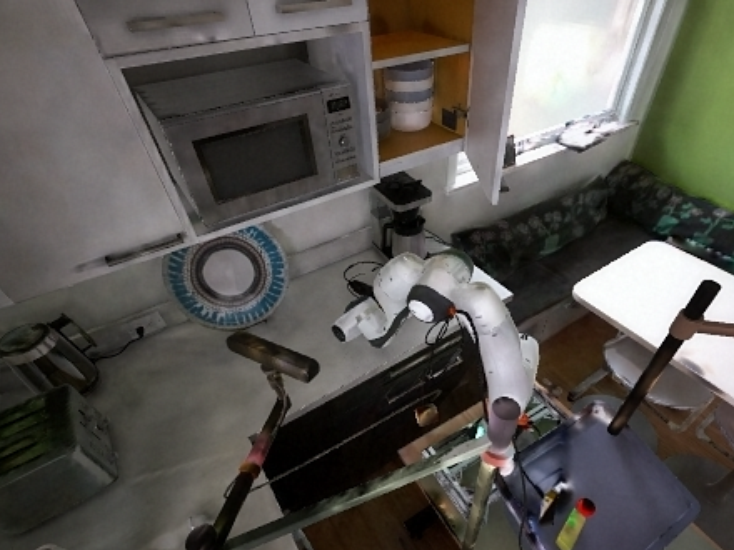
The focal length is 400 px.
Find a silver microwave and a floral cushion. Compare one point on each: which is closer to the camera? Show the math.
Silver microwave: at (199, 120), depth ~ 90.5 cm
Floral cushion: at (496, 255), depth ~ 218.5 cm
Compare the depths: 90.5 < 218.5
Closer to the camera: silver microwave
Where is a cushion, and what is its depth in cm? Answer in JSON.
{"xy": [678, 212], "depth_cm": 245.1}
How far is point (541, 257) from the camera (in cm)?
241.8
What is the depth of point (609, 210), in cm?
272.6
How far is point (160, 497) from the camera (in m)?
1.079
